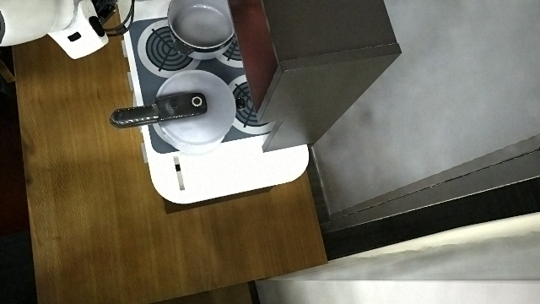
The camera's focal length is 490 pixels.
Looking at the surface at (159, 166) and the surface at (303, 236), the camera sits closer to the surface at (159, 166).
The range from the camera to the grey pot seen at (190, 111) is 0.763 metres.
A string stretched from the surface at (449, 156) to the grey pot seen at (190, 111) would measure 0.471 metres.
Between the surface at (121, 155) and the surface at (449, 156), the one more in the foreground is the surface at (449, 156).
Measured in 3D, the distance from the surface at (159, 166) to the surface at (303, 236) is 0.646 metres.
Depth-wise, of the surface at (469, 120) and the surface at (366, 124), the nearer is the surface at (469, 120).
